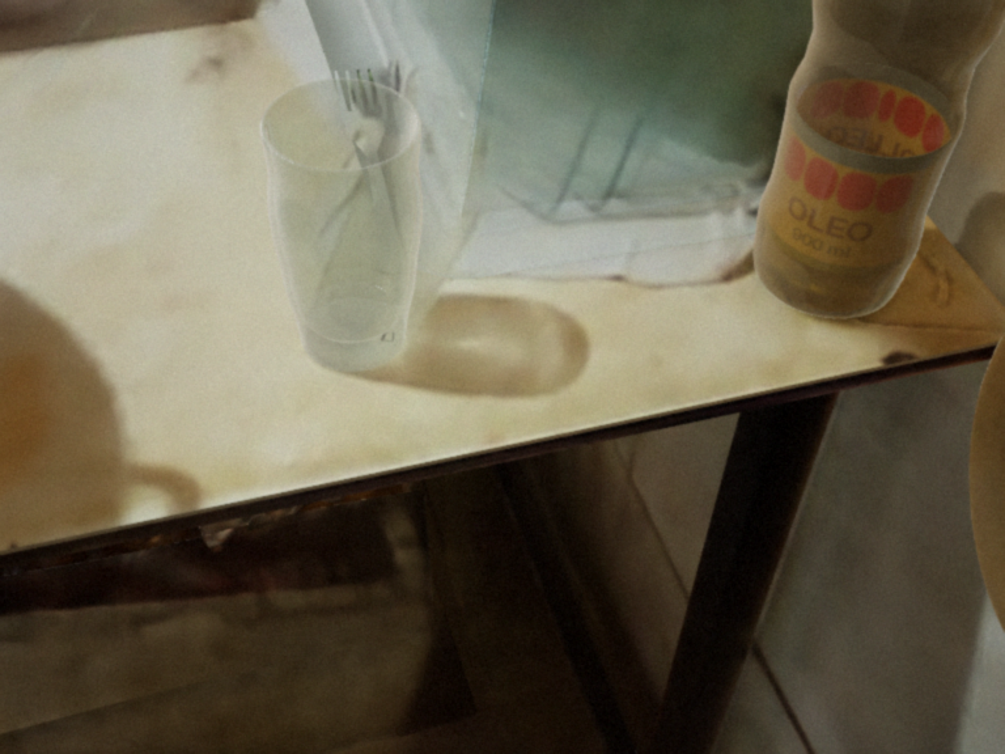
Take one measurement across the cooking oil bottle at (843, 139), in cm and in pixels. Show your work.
Real span ≈ 7.6 cm
Edge pixels: (782, 123), (944, 167)
Span in pixels = √((944 - 782)² + (167 - 123)²) = 168 px
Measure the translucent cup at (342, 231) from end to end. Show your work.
Real span ≈ 13.4 cm
Edge pixels: (339, 78), (345, 370)
Span in pixels = √((345 - 339)² + (370 - 78)²) = 292 px
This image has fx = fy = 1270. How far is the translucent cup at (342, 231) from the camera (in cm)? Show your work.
Distance = focal length × real span / span in pixels = 1270 × 13.4 / 292 = 58.3 cm
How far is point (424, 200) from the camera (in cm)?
68.5
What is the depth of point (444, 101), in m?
0.685
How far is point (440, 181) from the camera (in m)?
0.688
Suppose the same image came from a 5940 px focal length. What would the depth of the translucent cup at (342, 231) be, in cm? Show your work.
Distance = focal length × real span / span in pixels = 5940 × 13.4 / 292 = 272.6 cm
